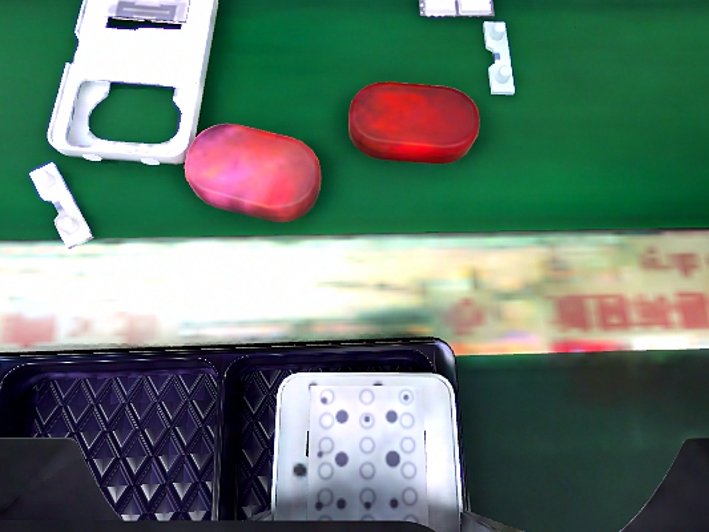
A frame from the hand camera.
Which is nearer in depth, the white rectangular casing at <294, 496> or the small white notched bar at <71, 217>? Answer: Comparing the white rectangular casing at <294, 496> and the small white notched bar at <71, 217>, the smaller distance from the camera belongs to the white rectangular casing.
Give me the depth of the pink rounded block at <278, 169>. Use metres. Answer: The range from the camera to the pink rounded block at <278, 169> is 0.193 meters.
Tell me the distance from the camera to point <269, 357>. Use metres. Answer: The distance between the lens and point <269, 357> is 0.169 meters.
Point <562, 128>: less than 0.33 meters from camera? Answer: yes
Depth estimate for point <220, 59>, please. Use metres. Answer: The picture puts point <220, 59> at a depth of 0.223 meters.
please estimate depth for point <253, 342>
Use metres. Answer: In this image, the depth of point <253, 342> is roughly 0.187 meters.
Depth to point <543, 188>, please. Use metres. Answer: The camera is separated from point <543, 188> by 0.210 meters.
